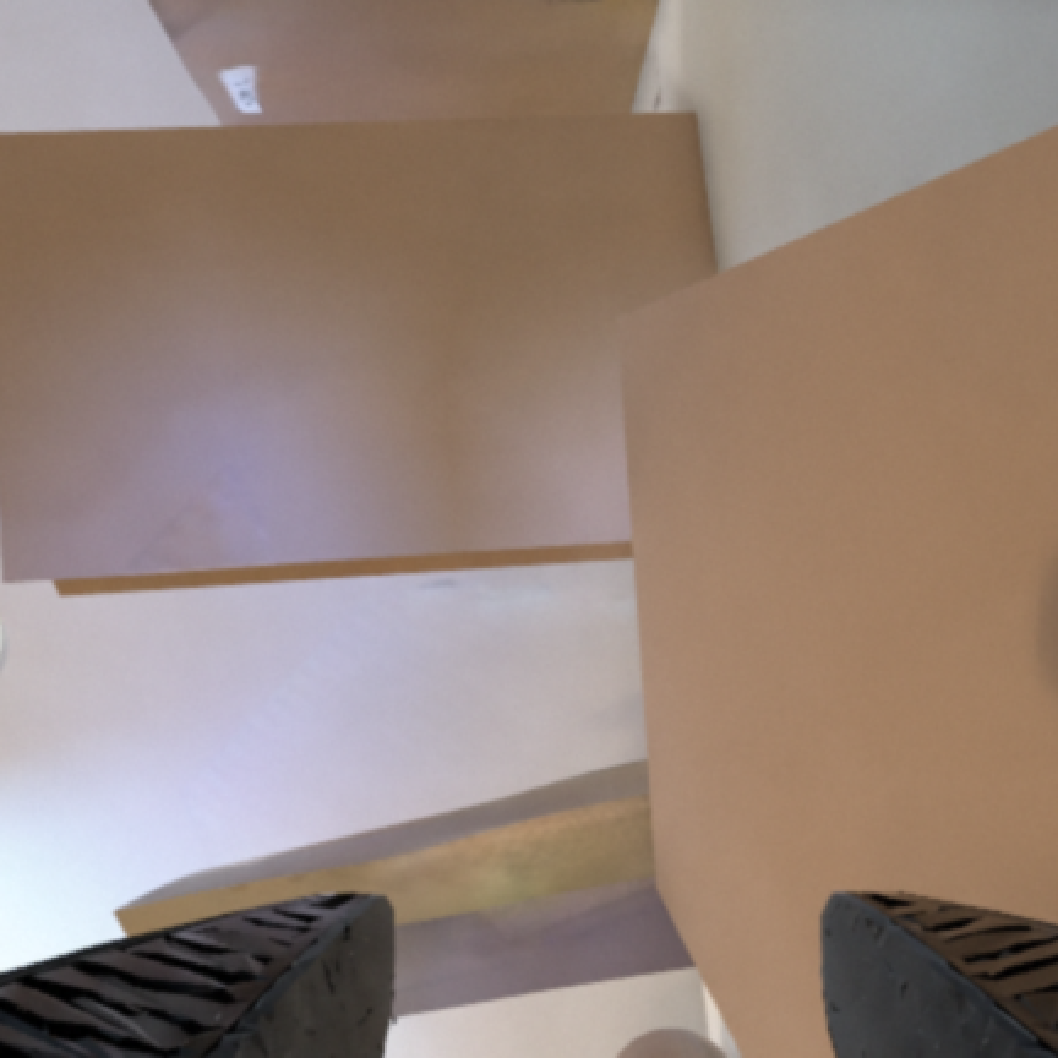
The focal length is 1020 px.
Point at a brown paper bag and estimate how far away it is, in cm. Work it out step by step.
Location: (214, 388)
Endpoints: (345, 122), (359, 575)
Apparent size = √((359 − 345)² + (575 − 122)²) = 453 px
Actual size ≈ 21.5 cm
Depth = focal length × actual size ÷ apparent size = 1020 × 21.5 ÷ 453 = 48.4 cm
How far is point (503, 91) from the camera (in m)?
0.637
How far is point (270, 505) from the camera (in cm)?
44.8
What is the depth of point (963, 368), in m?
0.128
